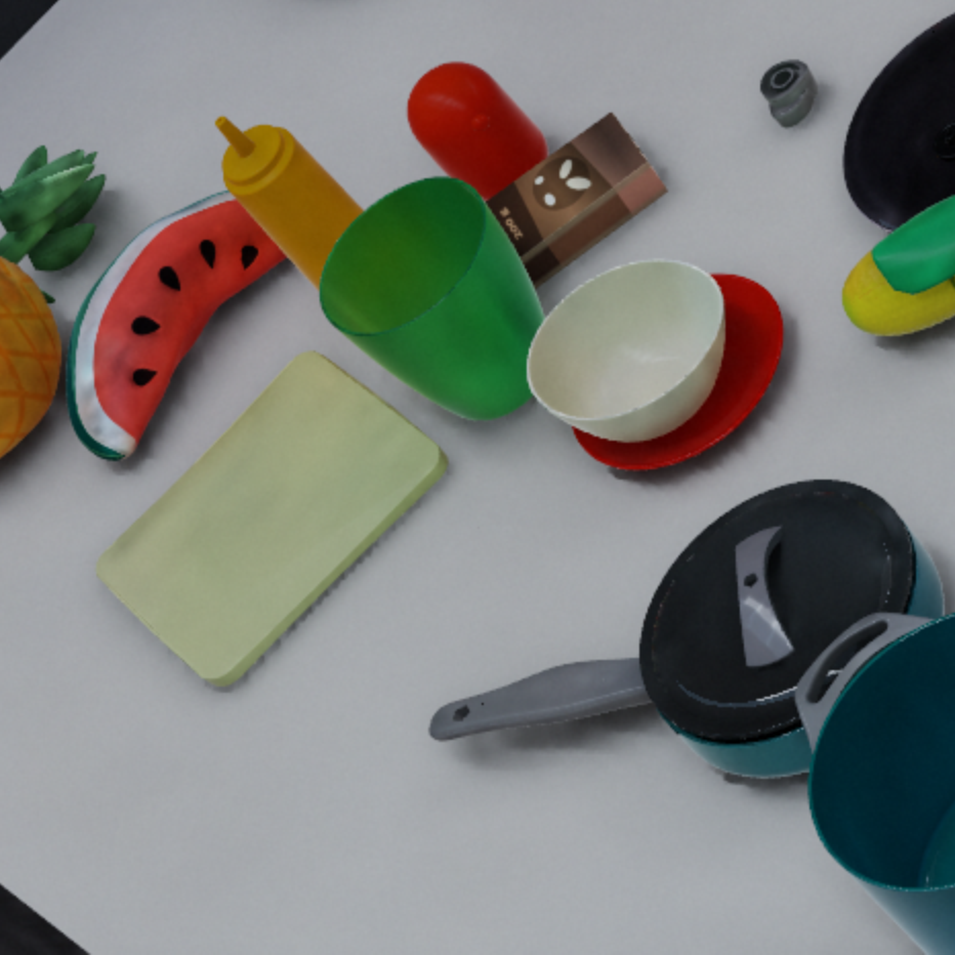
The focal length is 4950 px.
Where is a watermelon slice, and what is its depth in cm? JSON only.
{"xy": [167, 294], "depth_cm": 208.8}
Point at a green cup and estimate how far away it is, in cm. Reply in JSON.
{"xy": [472, 337], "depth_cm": 194.7}
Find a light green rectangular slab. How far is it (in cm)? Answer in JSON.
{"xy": [281, 535], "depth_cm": 200.2}
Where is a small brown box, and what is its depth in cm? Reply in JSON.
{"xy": [599, 191], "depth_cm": 201.8}
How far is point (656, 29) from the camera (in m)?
2.094
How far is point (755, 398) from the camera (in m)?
1.907
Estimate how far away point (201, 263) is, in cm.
209.5
